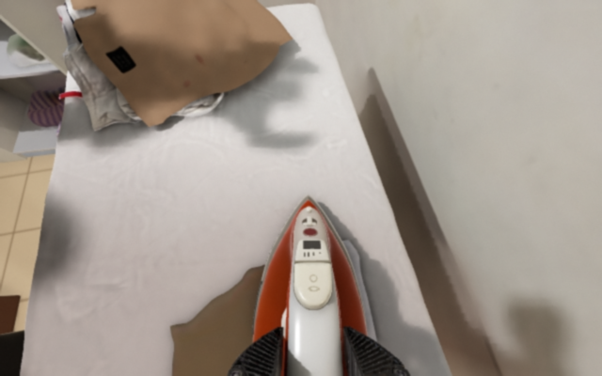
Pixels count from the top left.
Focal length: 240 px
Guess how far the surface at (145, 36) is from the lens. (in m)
0.336
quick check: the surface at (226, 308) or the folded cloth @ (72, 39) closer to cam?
surface at (226, 308)
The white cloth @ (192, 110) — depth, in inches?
14.4
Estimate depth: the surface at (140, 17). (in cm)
33.2
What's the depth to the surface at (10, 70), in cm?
96.4
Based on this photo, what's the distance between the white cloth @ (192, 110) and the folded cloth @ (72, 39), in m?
0.190
